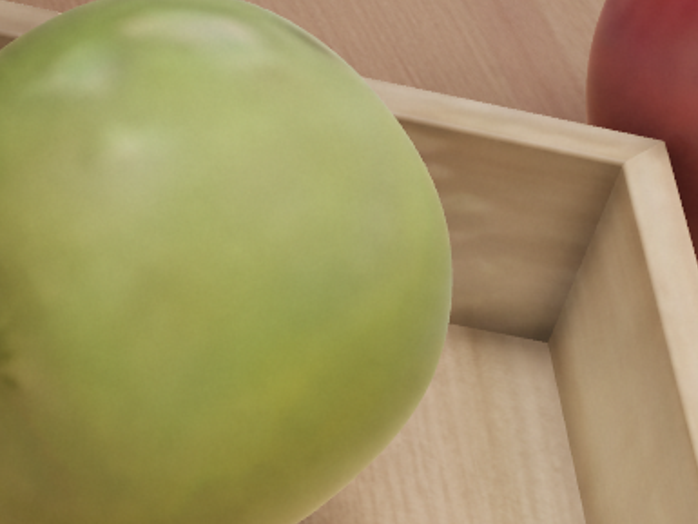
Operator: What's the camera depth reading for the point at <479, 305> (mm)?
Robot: About 566 millimeters
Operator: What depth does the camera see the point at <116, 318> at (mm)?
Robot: About 450 millimeters
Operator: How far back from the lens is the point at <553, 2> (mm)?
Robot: About 661 millimeters
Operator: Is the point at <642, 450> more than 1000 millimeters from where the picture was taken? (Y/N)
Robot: N
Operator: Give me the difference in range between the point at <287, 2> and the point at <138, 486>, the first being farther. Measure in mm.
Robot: About 175 millimeters
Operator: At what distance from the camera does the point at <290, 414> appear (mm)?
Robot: About 460 millimeters
